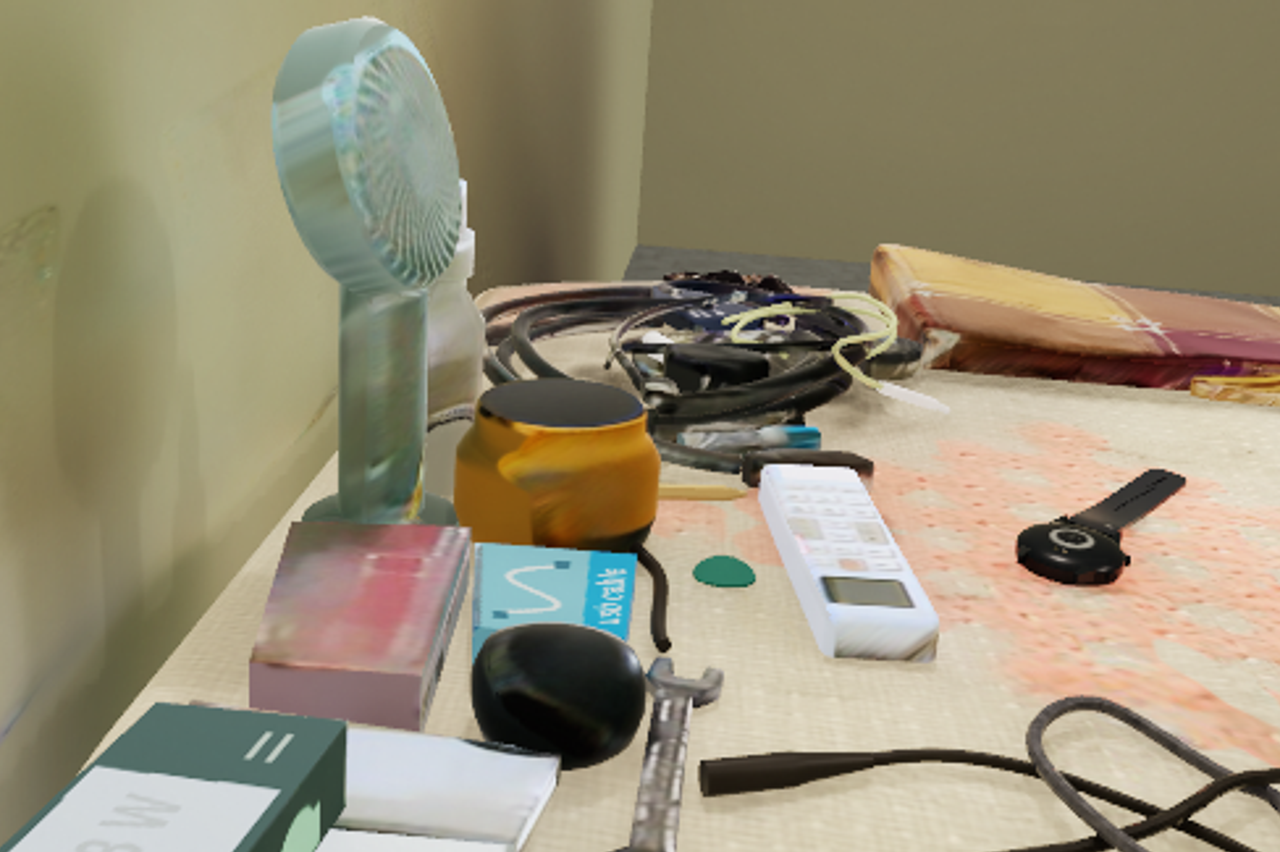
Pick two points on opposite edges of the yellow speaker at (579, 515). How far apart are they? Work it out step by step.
Real span ~ 7.8 cm
Opposite edges: (459, 521), (655, 512)
Apparent span = sqrt((655 - 459)**2 + (521 - 512)**2) = 196 px
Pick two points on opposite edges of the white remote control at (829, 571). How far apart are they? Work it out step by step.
Real span ~ 4.6 cm
Opposite edges: (792, 587), (896, 543)
Apparent span = sqrt((896 - 792)**2 + (587 - 543)**2) = 113 px
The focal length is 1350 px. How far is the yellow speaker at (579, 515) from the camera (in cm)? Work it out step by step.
Distance from the camera = focal length * real span / apparent span = 1350 * 7.8 / 196 = 53.7 cm
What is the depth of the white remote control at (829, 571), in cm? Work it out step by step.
Distance from the camera = focal length * real span / apparent span = 1350 * 4.6 / 113 = 55.0 cm
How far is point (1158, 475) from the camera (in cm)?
68.7
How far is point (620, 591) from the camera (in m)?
0.483
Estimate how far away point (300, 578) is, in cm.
46.1
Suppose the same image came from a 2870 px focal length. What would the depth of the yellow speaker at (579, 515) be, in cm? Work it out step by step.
Distance from the camera = focal length * real span / apparent span = 2870 * 7.8 / 196 = 114.2 cm
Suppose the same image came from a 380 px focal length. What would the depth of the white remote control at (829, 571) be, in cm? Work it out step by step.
Distance from the camera = focal length * real span / apparent span = 380 * 4.6 / 113 = 15.5 cm
